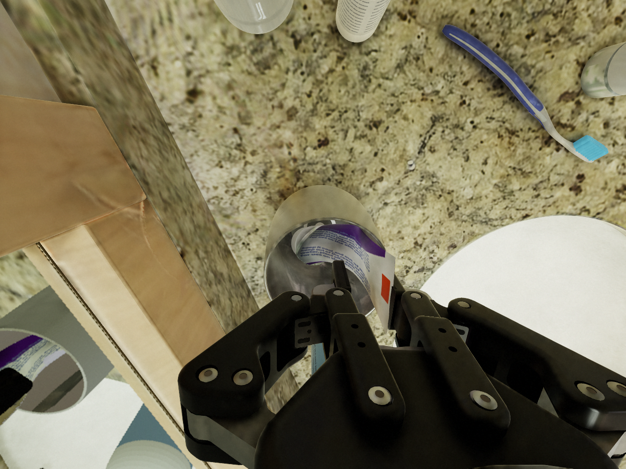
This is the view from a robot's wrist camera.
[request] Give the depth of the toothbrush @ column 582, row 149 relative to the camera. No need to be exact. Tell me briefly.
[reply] Around 10 in.
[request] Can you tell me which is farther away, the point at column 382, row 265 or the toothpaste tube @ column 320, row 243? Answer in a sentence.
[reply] The toothpaste tube @ column 320, row 243 sits farther back.
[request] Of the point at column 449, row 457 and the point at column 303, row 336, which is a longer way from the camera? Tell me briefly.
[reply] Farther: the point at column 303, row 336
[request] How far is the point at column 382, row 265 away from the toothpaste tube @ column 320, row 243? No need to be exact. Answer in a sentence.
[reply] It comes to 3 in.
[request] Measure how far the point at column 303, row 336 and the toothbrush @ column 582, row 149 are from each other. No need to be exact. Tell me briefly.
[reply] ~12 in
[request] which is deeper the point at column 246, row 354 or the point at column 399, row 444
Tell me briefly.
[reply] The point at column 246, row 354.
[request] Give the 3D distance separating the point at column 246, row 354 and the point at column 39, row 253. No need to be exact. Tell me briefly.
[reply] Estimated: 4 in.
